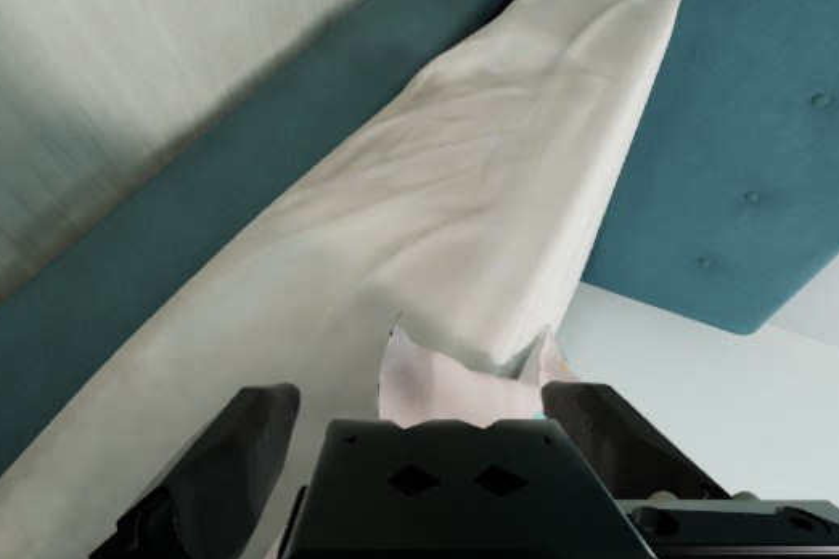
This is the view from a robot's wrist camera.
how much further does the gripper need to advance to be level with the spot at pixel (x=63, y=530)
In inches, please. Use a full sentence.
Measured along the approach axis, the fingertips are short of the spot at pixel (x=63, y=530) by 3.7 inches.

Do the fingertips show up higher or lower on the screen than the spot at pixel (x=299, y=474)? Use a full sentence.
In the photo, the fingertips appear higher than the spot at pixel (x=299, y=474).

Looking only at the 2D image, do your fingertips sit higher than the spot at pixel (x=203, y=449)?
Yes.

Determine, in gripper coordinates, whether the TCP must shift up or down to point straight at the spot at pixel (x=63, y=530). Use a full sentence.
In the gripper frame, pointing straight at the spot at pixel (x=63, y=530) requires the gripper to move down.

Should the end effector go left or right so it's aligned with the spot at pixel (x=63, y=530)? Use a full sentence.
From the hand's current position, the spot at pixel (x=63, y=530) is to the left.

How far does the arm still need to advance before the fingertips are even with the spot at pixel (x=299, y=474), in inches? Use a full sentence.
The approach-axis offset between the TCP and the spot at pixel (x=299, y=474) is 4.8 inches.

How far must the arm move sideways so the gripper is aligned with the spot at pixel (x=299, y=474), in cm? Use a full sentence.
To be in line with the spot at pixel (x=299, y=474), the fingertips should slide 7.2 centimetres to the left.

